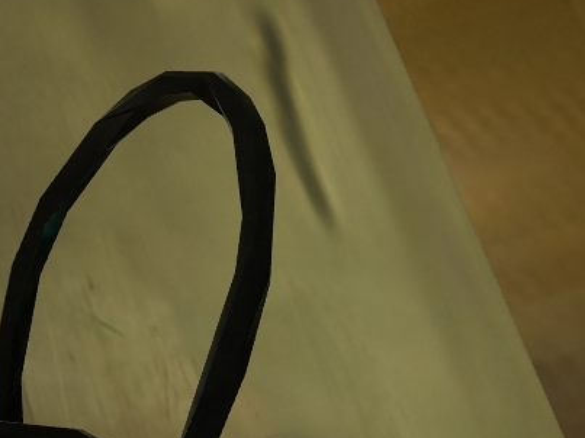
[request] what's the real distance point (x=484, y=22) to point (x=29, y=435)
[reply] My estimate is 155.0 centimetres.
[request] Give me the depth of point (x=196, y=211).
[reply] 61.3 centimetres, roughly.
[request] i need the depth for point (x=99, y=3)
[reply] Roughly 65.5 centimetres.
